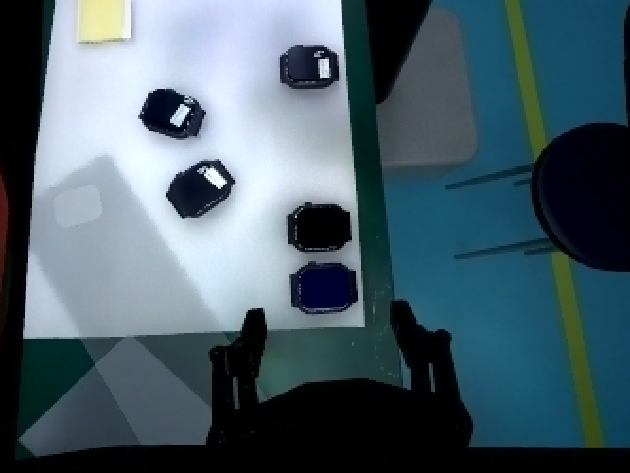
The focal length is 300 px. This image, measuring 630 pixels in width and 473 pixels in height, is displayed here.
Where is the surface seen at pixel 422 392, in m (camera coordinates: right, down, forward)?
(0.041, 0.056, 0.118)

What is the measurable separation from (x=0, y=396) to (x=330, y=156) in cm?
27.9

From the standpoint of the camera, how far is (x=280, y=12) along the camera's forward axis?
0.933 ft

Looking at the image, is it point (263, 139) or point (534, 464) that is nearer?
point (534, 464)

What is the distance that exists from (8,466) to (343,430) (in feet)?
0.370

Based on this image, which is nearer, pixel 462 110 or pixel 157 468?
pixel 157 468

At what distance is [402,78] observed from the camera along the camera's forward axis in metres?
0.786

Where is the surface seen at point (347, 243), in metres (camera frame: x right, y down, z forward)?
(0.030, 0.002, 0.273)

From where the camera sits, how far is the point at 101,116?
0.923ft

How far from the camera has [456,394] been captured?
121 mm

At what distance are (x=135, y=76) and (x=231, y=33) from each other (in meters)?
0.104

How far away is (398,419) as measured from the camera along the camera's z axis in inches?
4.37

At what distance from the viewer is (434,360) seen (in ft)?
0.495

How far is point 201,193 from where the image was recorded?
262 millimetres

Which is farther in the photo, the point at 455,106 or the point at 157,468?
the point at 455,106

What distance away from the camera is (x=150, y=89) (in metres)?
0.282

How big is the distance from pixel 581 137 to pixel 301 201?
0.640 metres

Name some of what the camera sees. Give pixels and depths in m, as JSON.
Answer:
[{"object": "black smartwatch", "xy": [214, 184], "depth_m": 0.263}, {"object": "white sheet", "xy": [224, 17], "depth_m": 0.285}, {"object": "clear plastic sheet", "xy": [129, 269], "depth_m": 0.272}]
